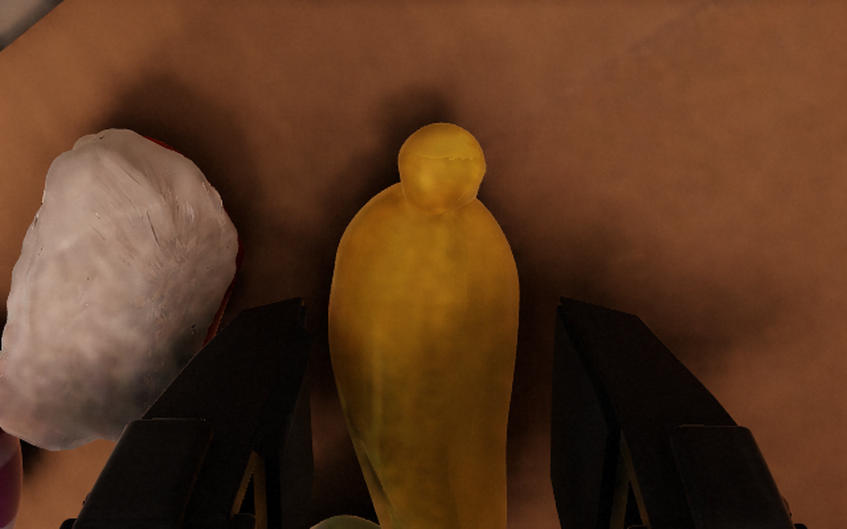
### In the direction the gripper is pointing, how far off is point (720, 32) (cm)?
approx. 1.7 centimeters

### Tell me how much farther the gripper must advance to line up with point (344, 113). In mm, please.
approx. 19 millimeters

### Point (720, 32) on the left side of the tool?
no

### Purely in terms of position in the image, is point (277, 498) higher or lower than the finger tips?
lower

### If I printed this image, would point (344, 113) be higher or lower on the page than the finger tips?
higher

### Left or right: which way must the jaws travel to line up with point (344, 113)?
left

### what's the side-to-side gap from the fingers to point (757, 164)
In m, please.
0.045 meters right

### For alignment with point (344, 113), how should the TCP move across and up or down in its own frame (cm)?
1.2 centimeters left / 3.3 centimeters up

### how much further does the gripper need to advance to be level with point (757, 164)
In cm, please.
approx. 1.6 centimeters

